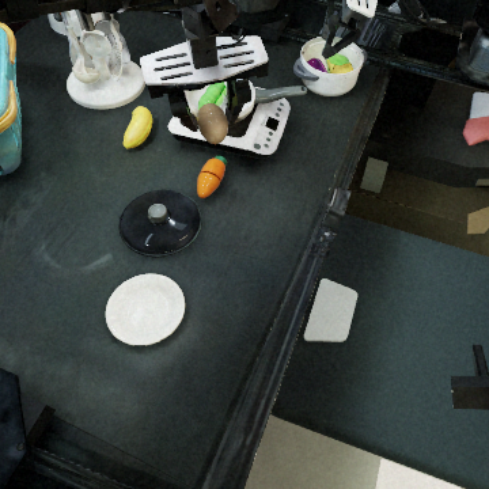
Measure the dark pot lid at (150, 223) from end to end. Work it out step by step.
Real size ≈ 11.9 cm
Opposite edges: (119, 223), (202, 223)
Apparent size = 202 - 119 = 83 px
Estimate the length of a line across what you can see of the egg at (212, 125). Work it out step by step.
Real size ≈ 5.6 cm
Opposite edges: (212, 103), (212, 143)
Apparent size = 143 - 103 = 40 px
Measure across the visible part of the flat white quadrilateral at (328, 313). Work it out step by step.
Real size ≈ 7.6 cm
Opposite edges: (312, 308), (351, 320)
Apparent size = √((351 - 312)² + (320 - 308)²) = 41 px
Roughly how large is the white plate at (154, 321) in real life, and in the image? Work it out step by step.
Real size ≈ 10.0 cm
Opposite edges: (105, 310), (184, 310)
Apparent size = 184 - 105 = 79 px
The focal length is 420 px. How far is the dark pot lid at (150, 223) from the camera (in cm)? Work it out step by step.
Distance = focal length × real size / apparent size = 420 × 11.9 / 83 = 60.2 cm
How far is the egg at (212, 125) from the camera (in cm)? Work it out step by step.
Distance = focal length × real size / apparent size = 420 × 5.6 / 40 = 58.8 cm
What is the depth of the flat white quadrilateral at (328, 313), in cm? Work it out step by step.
Distance = focal length × real size / apparent size = 420 × 7.6 / 41 = 77.9 cm
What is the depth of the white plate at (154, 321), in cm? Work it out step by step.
Distance = focal length × real size / apparent size = 420 × 10.0 / 79 = 53.2 cm
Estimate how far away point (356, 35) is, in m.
0.698
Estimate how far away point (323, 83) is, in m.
0.776
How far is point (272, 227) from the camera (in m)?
0.642
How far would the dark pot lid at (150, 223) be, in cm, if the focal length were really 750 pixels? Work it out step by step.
Distance = focal length × real size / apparent size = 750 × 11.9 / 83 = 107.5 cm
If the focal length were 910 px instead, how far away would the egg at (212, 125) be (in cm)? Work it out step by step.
Distance = focal length × real size / apparent size = 910 × 5.6 / 40 = 127.4 cm
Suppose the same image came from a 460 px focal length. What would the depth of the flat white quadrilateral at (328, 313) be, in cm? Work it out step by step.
Distance = focal length × real size / apparent size = 460 × 7.6 / 41 = 85.3 cm
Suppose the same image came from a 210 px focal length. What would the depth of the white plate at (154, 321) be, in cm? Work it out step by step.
Distance = focal length × real size / apparent size = 210 × 10.0 / 79 = 26.6 cm
